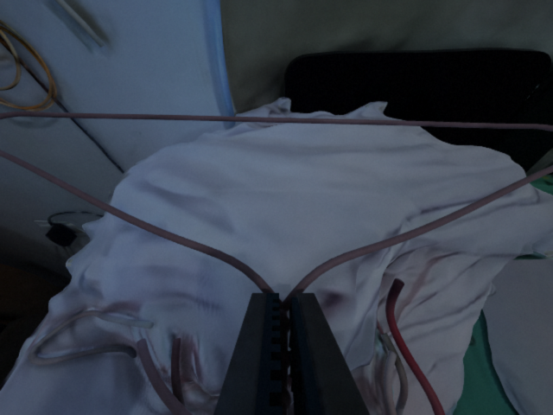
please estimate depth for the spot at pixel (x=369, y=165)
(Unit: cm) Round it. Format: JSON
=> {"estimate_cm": 16}
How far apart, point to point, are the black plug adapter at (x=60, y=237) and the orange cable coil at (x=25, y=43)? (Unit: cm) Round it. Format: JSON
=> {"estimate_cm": 59}
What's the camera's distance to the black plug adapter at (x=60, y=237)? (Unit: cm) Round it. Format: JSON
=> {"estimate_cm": 62}
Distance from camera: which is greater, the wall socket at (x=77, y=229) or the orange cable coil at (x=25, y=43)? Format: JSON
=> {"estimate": "wall socket"}
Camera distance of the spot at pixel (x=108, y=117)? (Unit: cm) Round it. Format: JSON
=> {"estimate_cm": 14}
